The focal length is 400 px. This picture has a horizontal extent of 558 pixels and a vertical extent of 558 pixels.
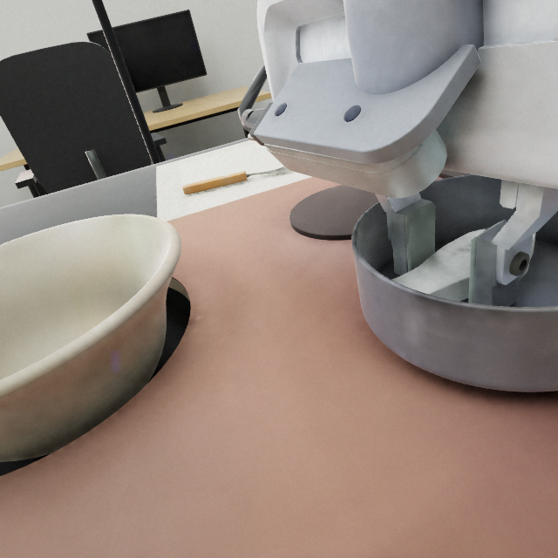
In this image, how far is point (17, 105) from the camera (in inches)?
56.17

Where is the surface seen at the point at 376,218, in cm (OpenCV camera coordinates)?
(5.0, -3.1, 20.6)

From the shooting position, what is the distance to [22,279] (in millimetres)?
273

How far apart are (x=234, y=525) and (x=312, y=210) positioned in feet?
0.774

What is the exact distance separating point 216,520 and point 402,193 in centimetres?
12.4

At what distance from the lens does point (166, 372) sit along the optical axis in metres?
0.195

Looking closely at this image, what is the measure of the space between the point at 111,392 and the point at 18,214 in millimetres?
645

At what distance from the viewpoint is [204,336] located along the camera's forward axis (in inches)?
8.42

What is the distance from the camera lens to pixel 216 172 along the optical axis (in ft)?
2.116

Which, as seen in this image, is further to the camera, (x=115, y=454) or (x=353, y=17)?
(x=115, y=454)

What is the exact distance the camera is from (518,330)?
12.3 cm

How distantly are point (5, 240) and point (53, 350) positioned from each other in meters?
0.401

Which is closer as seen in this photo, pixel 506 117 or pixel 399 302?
pixel 506 117

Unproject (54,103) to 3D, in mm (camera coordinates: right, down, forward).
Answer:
(-831, -650, 1474)

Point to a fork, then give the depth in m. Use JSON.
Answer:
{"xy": [224, 181], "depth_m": 0.563}

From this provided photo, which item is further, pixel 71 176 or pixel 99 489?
pixel 71 176

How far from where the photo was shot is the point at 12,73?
1375 mm

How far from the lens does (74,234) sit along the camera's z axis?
0.281 metres
